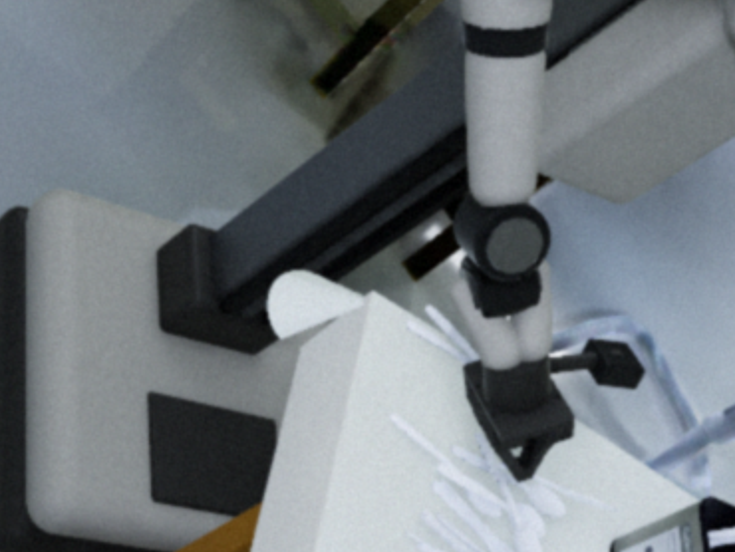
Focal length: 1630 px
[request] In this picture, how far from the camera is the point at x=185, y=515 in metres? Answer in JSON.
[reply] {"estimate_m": 2.03}
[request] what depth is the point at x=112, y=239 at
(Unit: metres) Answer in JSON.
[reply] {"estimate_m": 2.15}
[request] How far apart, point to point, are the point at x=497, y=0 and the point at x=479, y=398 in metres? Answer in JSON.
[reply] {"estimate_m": 0.35}
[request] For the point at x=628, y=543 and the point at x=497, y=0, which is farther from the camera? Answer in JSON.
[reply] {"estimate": "point at x=628, y=543"}
